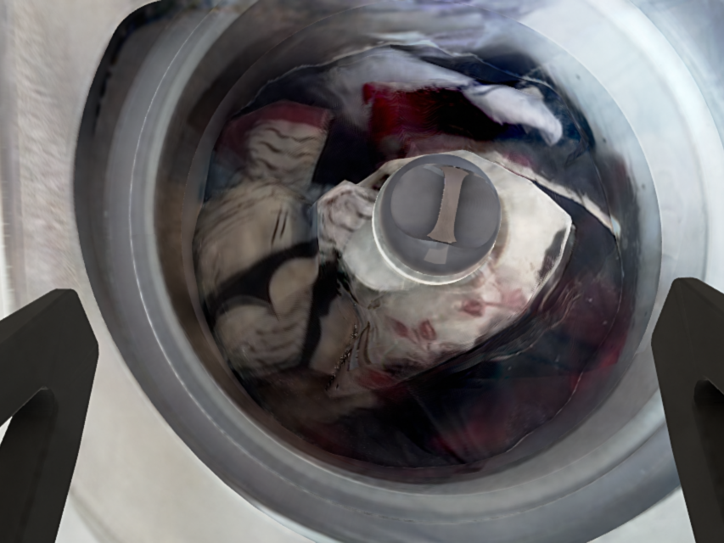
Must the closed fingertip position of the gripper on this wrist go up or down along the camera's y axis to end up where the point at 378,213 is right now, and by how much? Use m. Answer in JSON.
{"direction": "up", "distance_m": 0.058}

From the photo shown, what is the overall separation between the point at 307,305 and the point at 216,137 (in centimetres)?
20.3

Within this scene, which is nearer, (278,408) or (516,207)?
(516,207)

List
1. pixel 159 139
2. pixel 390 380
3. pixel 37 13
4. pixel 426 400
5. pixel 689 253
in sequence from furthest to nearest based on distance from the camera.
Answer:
pixel 426 400, pixel 390 380, pixel 689 253, pixel 159 139, pixel 37 13

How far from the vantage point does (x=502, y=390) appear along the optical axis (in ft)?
2.37

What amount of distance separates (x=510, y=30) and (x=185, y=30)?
0.34m

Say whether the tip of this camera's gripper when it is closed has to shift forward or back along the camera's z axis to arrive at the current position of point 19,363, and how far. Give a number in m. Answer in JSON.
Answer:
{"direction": "back", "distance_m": 0.017}

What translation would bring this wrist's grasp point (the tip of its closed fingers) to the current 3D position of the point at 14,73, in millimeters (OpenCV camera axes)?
(-196, -118, 274)

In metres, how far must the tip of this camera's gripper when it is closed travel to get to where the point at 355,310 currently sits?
0.58

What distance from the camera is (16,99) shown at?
1.232 feet

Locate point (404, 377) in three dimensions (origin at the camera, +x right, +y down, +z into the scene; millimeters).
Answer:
(44, 110, 689)

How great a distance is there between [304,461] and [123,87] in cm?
32.4

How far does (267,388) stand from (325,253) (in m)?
0.18

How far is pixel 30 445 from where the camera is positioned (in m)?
0.09

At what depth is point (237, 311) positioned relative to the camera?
69.1 cm

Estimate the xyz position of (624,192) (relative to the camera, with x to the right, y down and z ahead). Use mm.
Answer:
(291, -88, 723)

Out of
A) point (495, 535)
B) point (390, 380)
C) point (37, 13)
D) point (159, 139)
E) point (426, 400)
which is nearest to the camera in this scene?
point (37, 13)

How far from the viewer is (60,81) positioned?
436mm

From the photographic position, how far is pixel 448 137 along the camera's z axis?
735 millimetres

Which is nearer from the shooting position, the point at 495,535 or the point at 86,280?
the point at 86,280

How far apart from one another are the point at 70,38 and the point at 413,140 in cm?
38.0

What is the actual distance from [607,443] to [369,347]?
236mm

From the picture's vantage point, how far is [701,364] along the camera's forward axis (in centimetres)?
8.7

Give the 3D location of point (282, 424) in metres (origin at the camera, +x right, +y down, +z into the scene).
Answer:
(-0.084, 0.161, 0.698)

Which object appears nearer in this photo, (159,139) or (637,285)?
(159,139)

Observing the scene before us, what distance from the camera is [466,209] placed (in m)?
0.56

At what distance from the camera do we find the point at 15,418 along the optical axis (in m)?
0.09
